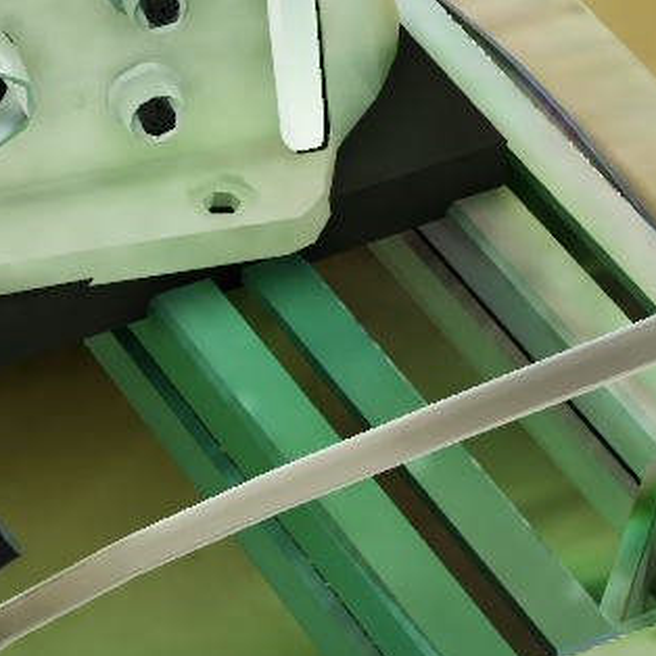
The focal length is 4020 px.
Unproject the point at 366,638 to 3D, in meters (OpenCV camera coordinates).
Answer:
(0.008, 0.067, 0.866)

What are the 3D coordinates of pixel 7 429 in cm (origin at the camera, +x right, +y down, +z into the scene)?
(-7.5, 2.4, 93.6)

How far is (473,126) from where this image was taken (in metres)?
0.942

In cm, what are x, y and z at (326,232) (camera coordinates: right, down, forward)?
(0.0, -2.2, 92.7)

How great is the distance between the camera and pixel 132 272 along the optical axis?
901 millimetres

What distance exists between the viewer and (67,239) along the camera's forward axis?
89.7cm

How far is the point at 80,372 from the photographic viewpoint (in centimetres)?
95.3

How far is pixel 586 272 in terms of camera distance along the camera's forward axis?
925 millimetres

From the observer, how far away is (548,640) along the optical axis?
32.83 inches

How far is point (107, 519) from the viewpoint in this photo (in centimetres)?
91.5

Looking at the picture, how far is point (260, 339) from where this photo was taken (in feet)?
2.989

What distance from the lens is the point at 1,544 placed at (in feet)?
2.487
